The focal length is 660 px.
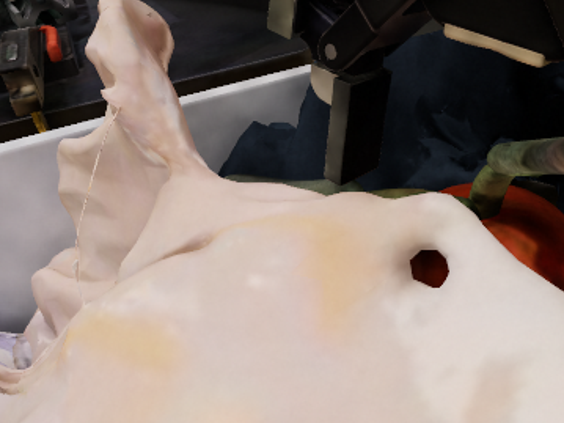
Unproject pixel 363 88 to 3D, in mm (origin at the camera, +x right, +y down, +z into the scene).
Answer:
(26, -39, 207)

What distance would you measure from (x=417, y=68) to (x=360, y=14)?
91 mm

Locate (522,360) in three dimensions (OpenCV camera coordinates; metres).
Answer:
(0.047, 0.029, 0.123)

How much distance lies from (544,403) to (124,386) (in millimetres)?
87

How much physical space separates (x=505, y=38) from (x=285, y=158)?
0.388 ft

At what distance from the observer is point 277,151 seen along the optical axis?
26.2cm

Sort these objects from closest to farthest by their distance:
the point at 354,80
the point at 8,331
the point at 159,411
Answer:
the point at 159,411
the point at 354,80
the point at 8,331

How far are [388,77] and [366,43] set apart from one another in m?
0.03

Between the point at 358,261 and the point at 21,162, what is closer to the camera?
the point at 358,261

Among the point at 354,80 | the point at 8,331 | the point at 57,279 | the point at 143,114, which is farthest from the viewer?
the point at 8,331

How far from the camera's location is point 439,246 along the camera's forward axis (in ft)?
0.51

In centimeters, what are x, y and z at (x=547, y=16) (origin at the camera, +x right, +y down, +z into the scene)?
(6.3, -4.7, 14.9)

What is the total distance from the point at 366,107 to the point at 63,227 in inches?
5.38

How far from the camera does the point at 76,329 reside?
15.7cm

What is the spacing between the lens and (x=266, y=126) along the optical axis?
0.27m

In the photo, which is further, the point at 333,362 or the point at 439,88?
the point at 439,88

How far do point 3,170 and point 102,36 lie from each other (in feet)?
0.37

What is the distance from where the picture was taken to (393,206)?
0.16m

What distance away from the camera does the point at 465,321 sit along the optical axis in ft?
0.46

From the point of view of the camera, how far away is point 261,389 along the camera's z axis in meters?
0.14

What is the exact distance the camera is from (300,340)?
0.15 metres

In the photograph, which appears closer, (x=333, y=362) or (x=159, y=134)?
(x=333, y=362)

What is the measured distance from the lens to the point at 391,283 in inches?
6.15
